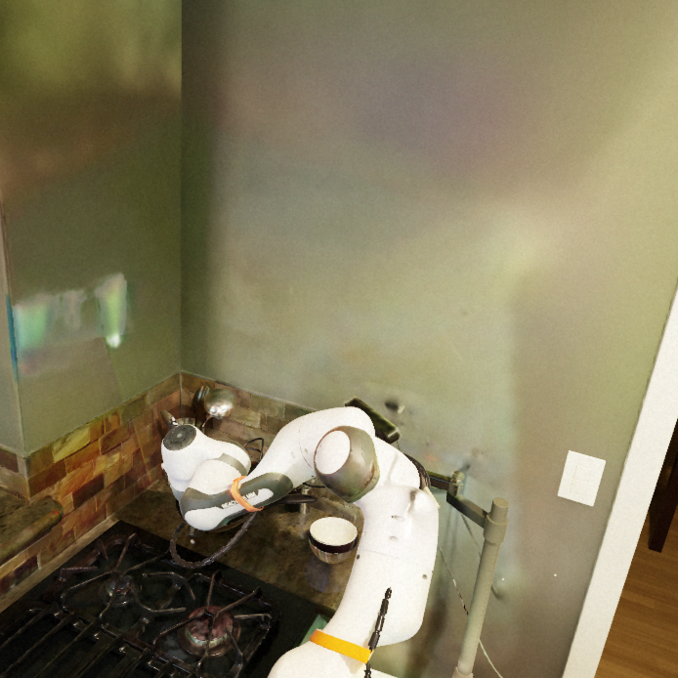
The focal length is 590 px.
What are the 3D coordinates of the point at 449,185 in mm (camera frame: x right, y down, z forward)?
(233, -323, 1239)

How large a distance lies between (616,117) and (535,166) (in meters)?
0.161

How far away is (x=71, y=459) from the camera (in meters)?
1.348

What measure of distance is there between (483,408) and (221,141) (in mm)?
887

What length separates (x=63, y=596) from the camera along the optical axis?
47.38 inches

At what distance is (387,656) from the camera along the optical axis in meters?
1.698

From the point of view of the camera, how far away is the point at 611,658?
238.6 cm

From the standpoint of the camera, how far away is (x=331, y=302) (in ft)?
4.700

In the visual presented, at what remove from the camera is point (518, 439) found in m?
1.349

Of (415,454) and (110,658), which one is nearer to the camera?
(110,658)

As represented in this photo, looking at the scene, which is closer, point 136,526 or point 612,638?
point 136,526

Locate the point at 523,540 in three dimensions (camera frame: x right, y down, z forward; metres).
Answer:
(0.437, 0.478, 1.420)

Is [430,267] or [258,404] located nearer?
[430,267]

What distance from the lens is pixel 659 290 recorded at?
1144 mm

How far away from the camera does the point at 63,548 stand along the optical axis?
138.7cm

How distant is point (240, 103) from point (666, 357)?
106.8 centimetres

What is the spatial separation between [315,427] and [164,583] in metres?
0.602
